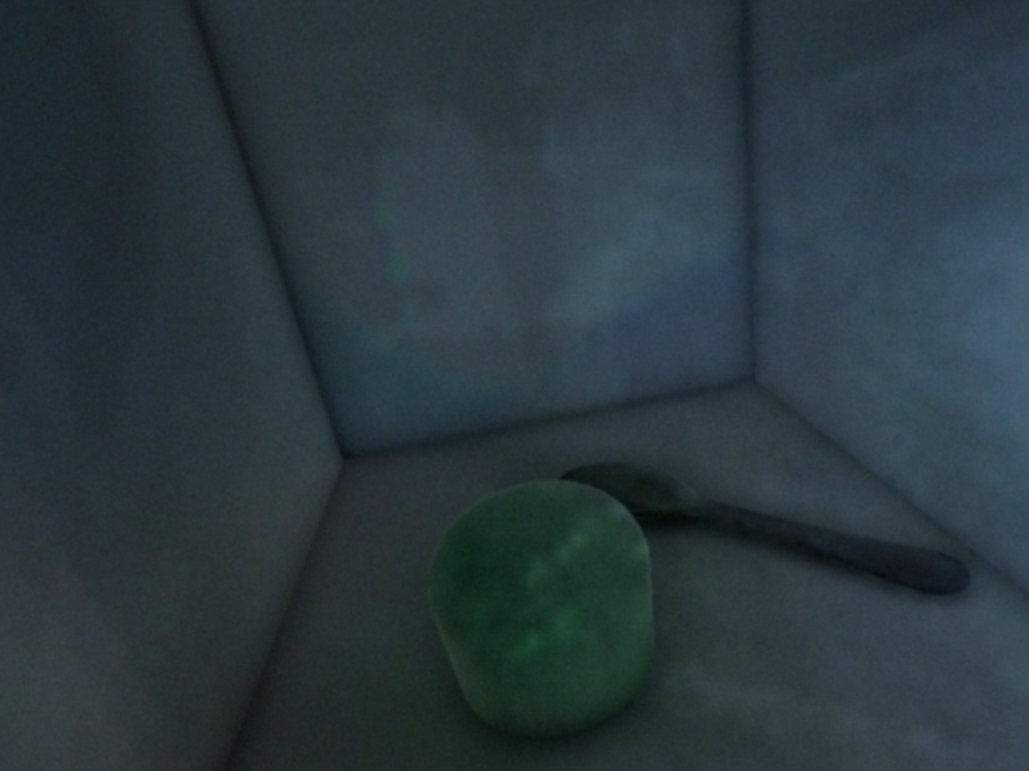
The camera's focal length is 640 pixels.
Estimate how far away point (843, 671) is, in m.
0.18
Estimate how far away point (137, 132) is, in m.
0.20
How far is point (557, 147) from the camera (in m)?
0.31
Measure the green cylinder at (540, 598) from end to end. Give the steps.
Physical span ≈ 6.7 cm
Opposite edges: (535, 482), (546, 735)
Span in the image = √((546 − 535)² + (735 − 482)²) = 253 px
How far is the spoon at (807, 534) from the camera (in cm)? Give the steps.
Physical span ≈ 16.0 cm
Opposite edges: (565, 472), (970, 576)
Span in the image = √((970 − 565)² + (576 − 472)²) = 418 px
Distance = focal length × physical span / span in the image = 640 × 16.0 / 418 = 24.5 cm
